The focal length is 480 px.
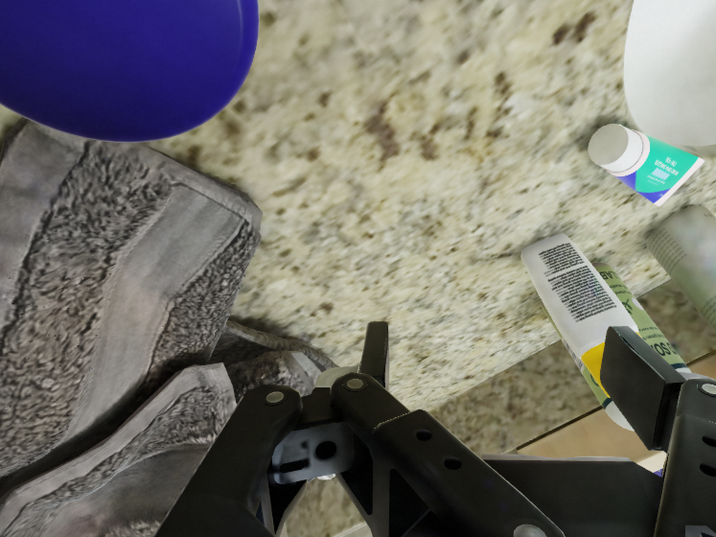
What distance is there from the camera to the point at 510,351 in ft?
1.57

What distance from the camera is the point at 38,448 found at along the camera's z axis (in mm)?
208

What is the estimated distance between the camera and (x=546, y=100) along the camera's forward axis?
24.0cm

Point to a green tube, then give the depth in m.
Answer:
[656, 167], 0.277 m

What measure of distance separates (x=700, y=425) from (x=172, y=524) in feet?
0.32

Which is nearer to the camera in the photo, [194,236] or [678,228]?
[194,236]

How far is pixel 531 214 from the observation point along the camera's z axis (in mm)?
310

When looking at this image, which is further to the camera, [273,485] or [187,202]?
[187,202]

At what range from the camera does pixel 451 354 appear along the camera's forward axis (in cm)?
44.3

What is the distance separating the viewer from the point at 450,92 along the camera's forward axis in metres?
0.22

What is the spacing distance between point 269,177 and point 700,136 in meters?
0.34

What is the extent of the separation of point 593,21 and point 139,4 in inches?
8.62

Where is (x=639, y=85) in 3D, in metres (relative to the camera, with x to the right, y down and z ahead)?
(0.226, -0.146, 0.371)

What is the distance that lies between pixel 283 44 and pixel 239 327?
0.551ft

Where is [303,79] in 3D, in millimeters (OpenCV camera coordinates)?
(-21, -77, 199)

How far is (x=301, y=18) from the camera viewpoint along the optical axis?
0.18 meters

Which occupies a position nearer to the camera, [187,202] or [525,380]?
[187,202]

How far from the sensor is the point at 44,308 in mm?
198
